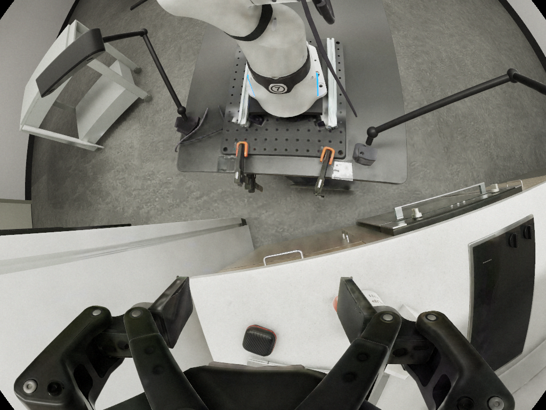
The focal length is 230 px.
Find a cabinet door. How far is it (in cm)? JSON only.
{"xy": [321, 245], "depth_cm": 75.3}
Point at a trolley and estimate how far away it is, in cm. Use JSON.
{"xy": [121, 89], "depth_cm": 130.5}
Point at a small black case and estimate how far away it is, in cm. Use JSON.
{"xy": [259, 346], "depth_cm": 44.3}
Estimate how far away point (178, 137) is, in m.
1.508
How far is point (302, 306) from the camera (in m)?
0.462
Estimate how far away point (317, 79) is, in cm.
40.9
